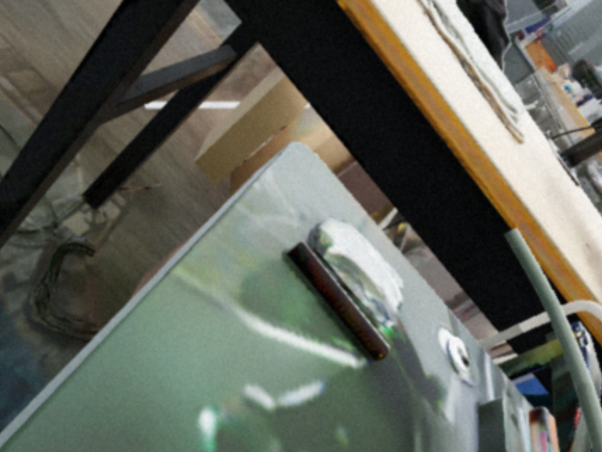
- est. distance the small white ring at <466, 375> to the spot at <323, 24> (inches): 11.5
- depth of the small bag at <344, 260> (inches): 7.6
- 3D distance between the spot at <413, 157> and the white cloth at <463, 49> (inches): 6.5
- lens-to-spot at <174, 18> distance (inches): 17.7
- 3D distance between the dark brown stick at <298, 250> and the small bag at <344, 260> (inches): 0.9
